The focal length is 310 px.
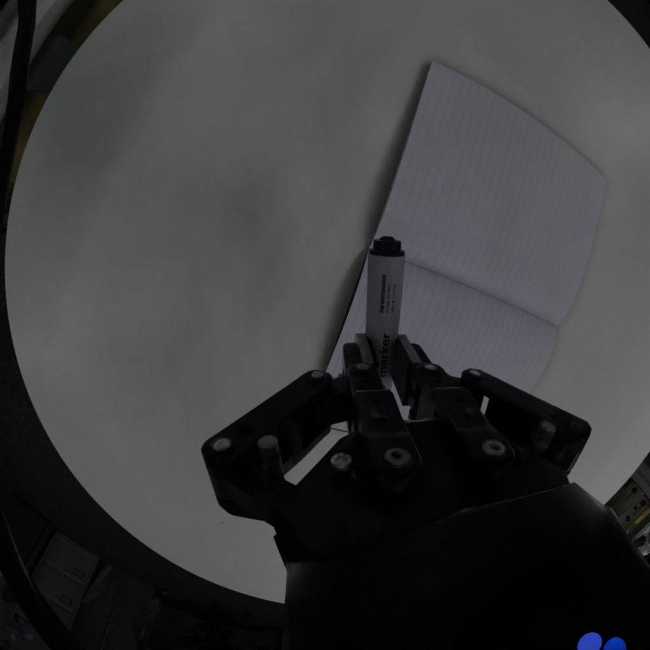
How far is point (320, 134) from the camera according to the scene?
214mm

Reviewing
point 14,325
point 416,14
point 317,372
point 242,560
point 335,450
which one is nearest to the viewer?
point 335,450

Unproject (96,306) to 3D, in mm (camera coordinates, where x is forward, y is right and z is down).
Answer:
(254, -225, -18)

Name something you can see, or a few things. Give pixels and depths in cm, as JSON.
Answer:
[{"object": "white marker", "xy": [388, 265], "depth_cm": 13.9}]

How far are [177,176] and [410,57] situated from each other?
0.219m

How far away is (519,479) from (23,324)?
456mm

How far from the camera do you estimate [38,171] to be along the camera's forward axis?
0.200m

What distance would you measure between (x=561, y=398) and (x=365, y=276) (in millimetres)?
307

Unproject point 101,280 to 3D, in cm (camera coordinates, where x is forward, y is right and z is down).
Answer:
(24.5, -21.3, -4.3)

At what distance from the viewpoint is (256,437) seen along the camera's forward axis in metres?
0.083

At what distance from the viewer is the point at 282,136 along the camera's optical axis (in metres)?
0.213

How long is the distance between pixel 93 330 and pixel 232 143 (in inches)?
8.91

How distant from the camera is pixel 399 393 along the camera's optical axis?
0.145 metres

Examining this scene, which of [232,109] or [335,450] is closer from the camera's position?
[335,450]

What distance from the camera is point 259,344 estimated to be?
0.273 metres

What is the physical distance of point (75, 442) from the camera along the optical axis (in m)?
0.315

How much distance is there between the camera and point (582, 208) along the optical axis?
22.6 centimetres

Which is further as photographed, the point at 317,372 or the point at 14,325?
the point at 14,325
